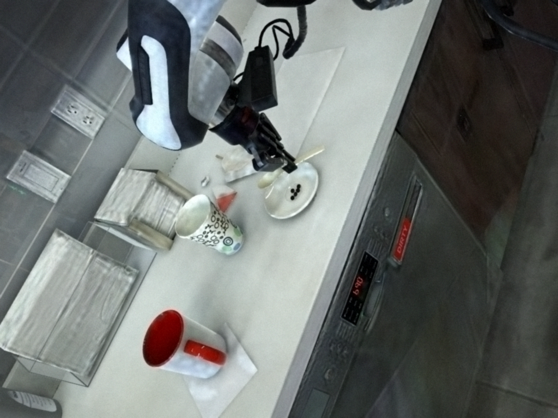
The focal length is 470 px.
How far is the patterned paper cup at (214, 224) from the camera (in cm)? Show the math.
Physical span ≈ 12.9 cm
Edge pixels: (179, 211), (244, 235)
Span in the image = √((244 − 179)² + (235 − 211)²) = 69 px
Depth = focal length × physical span ÷ span in the image = 470 × 12.9 ÷ 69 = 87.9 cm
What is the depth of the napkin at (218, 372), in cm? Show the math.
Physical span ≈ 12.2 cm
Edge pixels: (195, 401), (241, 346)
Span in the image = √((241 − 195)² + (401 − 346)²) = 72 px
Depth = focal length × physical span ÷ span in the image = 470 × 12.2 ÷ 72 = 79.6 cm
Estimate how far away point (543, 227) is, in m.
1.425
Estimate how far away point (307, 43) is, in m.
1.103
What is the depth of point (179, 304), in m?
0.925
